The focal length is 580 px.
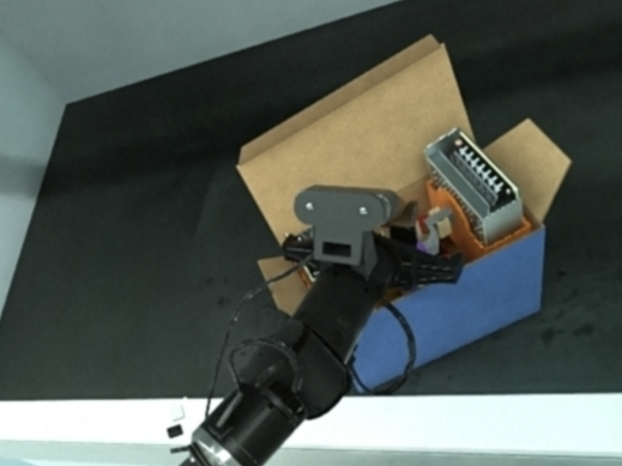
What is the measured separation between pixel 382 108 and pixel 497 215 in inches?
6.28

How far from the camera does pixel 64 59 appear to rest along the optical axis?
4.119 ft

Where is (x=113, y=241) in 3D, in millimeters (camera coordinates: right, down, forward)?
(-371, 14, 1058)

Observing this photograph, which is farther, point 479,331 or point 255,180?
point 479,331

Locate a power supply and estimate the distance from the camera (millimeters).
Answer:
(487,191), 612 millimeters

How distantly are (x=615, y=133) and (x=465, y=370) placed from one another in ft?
1.233

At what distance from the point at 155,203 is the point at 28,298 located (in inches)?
12.24

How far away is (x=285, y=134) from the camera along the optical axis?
63.5cm

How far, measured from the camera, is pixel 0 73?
1161 millimetres

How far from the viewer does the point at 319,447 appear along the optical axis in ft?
2.463

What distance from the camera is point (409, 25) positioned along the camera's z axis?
1123 millimetres

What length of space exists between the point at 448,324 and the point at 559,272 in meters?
0.173

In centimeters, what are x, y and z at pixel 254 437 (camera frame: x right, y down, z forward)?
(-4.0, 14.8, 40.6)

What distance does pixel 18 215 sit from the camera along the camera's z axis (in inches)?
44.87

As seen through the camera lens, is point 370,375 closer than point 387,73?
No

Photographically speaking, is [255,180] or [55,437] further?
[55,437]

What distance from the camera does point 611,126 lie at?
0.889m

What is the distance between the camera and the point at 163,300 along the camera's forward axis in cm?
94.4
